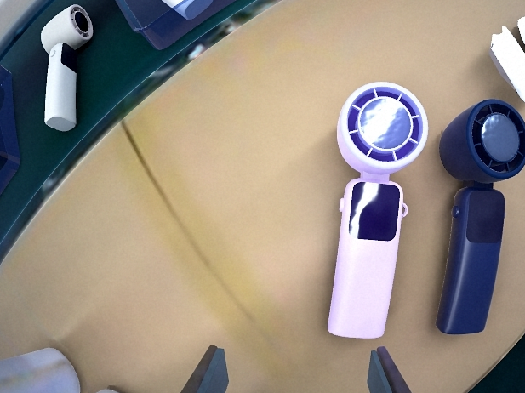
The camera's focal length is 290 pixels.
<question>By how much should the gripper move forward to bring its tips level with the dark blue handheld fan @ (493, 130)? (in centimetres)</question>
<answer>~4.9 cm</answer>
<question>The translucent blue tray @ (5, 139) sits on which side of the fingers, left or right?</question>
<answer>left</answer>
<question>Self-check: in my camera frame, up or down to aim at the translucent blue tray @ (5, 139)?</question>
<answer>up</answer>
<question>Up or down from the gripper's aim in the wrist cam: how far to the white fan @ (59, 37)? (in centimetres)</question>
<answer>up 24.2 cm</answer>
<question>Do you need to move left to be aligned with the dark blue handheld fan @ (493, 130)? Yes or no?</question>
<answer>no</answer>
